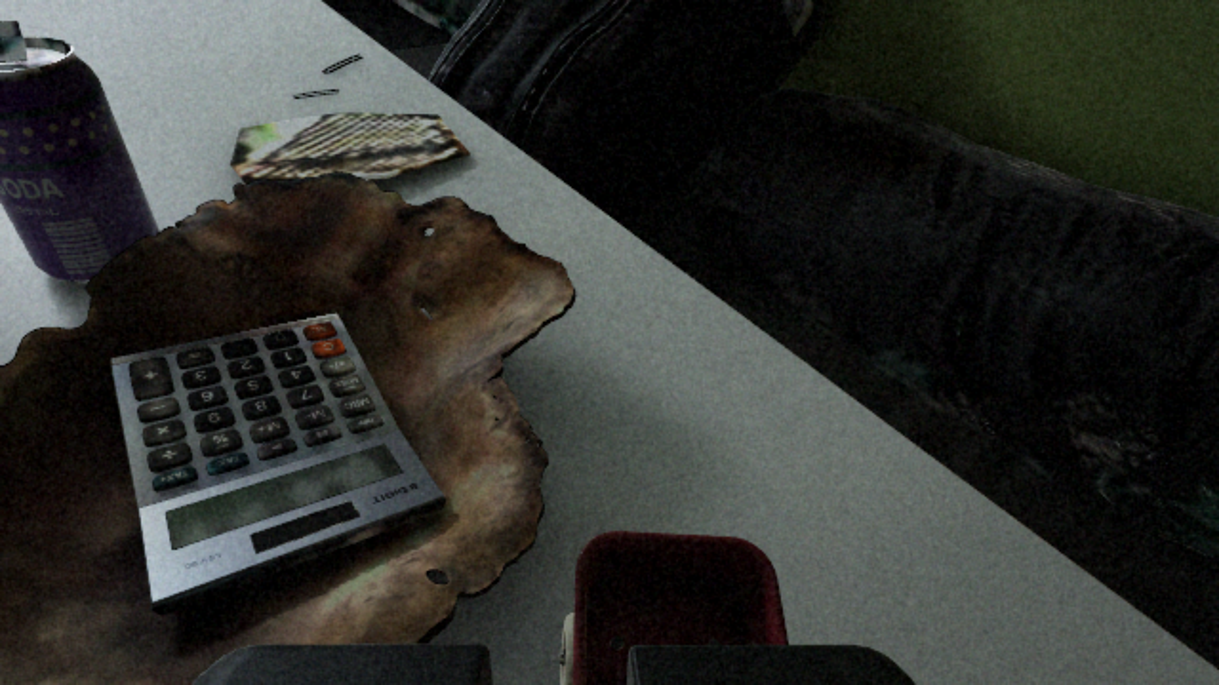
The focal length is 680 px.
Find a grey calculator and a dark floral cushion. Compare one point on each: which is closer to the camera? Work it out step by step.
Grey calculator: pixel (313, 430), depth ≈ 29.0 cm
Dark floral cushion: pixel (901, 250), depth ≈ 71.6 cm
Depths: 29.0 < 71.6
Closer to the camera: grey calculator
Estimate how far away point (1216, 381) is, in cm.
56.7
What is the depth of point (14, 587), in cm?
23.3
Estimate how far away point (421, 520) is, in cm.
26.9
